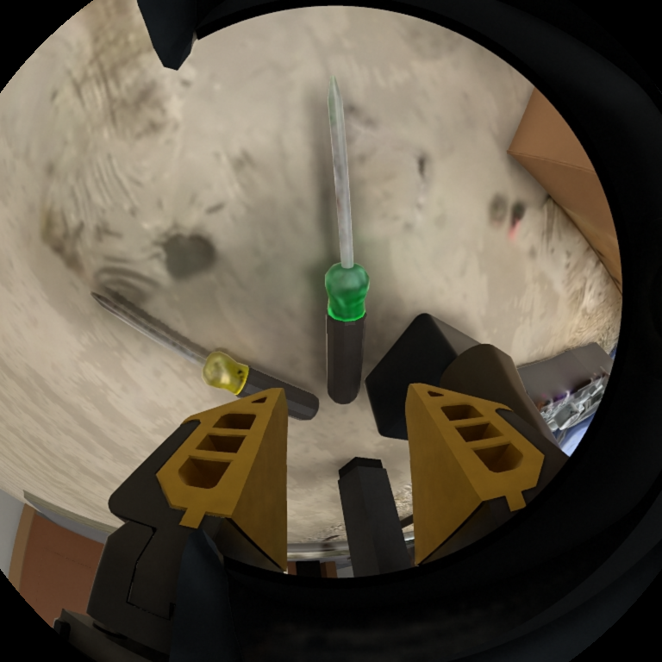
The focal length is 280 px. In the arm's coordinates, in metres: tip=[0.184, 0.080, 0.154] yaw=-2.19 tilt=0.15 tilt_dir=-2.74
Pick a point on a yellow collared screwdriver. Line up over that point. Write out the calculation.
Yellow collared screwdriver: pixel (250, 383)
Spot straight below the gripper: (323, 288)
Offset right in the image ≈ -0.053 m
Offset up in the image ≈ -0.051 m
Image right, in the arm's axes = (cos(yaw), sin(yaw)) = (cos(-2.19), sin(-2.19)) = (-0.580, -0.814)
Image up, in the arm's axes = (-sin(yaw), cos(yaw)) = (0.814, -0.580)
Move = offset right · image right + offset up · image up = -0.053 · (-0.580, -0.814) + (-0.051) · (0.814, -0.580) = (-0.011, 0.073) m
New position = tip + move = (0.184, 0.080) + (-0.011, 0.073) = (0.173, 0.153) m
Length of the move = √((-0.011)² + 0.073²) = 0.074 m
Lined up before the move (within 0.02 m)? 0.074 ≥ 0.02, so no
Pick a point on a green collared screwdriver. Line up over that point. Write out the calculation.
Green collared screwdriver: pixel (348, 297)
Spot straight below the gripper: (323, 288)
Offset right in the image ≈ 0.011 m
Offset up in the image ≈ 0.007 m (as if seen from straight overhead; perspective puts the point's pixel below the landing spot)
Image right, in the arm's axes = (cos(yaw), sin(yaw)) = (cos(-2.19), sin(-2.19)) = (-0.580, -0.814)
Image up, in the arm's axes = (-sin(yaw), cos(yaw)) = (0.814, -0.580)
Move = offset right · image right + offset up · image up = 0.011 · (-0.580, -0.814) + 0.007 · (0.814, -0.580) = (-0.001, -0.013) m
New position = tip + move = (0.184, 0.080) + (-0.001, -0.013) = (0.183, 0.067) m
Length of the move = √((-0.001)² + (-0.013)²) = 0.013 m
Lined up before the move (within 0.02 m)? 0.013 < 0.02, so yes
